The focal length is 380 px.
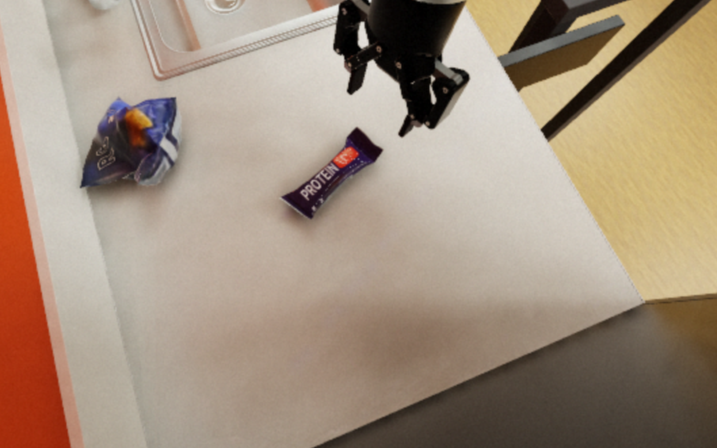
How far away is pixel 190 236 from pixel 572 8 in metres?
0.636

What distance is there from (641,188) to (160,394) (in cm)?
174.0

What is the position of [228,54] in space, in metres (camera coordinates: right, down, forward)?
(-0.193, -0.248, 0.540)

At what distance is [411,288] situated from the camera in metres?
0.468

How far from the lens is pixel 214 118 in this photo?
1.684 feet

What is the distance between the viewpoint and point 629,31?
1.739 m

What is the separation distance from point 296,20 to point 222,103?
172 mm

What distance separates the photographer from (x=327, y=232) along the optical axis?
1.574 feet

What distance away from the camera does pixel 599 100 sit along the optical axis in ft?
5.344

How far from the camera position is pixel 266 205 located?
48.4 centimetres

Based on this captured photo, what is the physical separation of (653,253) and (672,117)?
0.595 metres

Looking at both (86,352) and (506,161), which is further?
(506,161)

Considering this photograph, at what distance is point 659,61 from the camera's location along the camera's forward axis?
1.704m

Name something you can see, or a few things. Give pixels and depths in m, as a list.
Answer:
- purple snack bar (321, 182): 0.470 m
- blue snack bag (148, 136): 0.428 m

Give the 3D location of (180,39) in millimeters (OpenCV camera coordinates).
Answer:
(-320, -329, 653)

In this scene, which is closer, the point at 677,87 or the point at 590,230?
the point at 590,230

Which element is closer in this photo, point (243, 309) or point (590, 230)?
point (243, 309)

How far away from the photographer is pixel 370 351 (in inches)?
17.46
